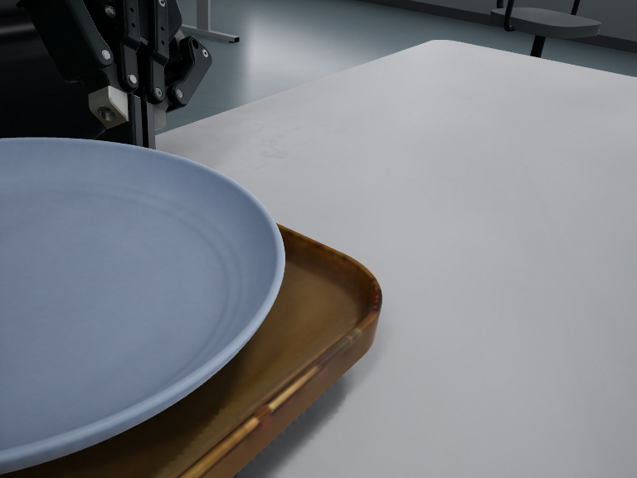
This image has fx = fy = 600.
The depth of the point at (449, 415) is 24 cm.
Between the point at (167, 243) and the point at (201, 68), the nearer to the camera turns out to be the point at (167, 243).
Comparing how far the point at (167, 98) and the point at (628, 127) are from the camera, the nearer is the point at (167, 98).
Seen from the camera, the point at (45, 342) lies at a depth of 20 cm.
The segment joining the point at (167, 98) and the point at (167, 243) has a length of 13 cm.
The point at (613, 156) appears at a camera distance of 52 cm.
